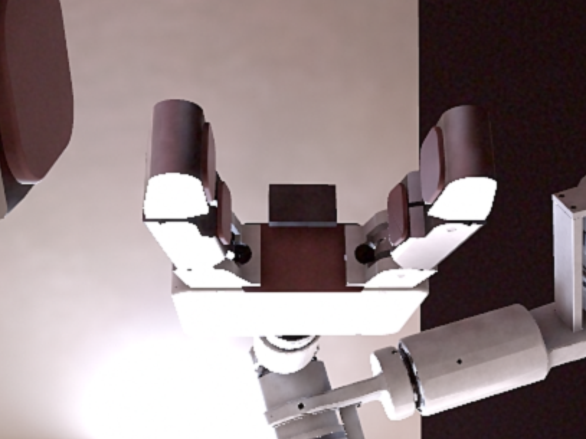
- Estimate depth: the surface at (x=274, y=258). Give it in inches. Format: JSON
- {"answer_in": 19.4}
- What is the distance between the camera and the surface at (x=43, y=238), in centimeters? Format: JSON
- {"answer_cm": 92.0}
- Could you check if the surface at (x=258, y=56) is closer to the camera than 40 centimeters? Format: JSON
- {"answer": false}
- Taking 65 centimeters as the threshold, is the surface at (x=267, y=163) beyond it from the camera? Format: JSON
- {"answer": true}
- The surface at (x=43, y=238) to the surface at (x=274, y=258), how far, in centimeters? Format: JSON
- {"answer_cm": 49.8}
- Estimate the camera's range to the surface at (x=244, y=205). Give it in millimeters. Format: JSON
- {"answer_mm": 940}
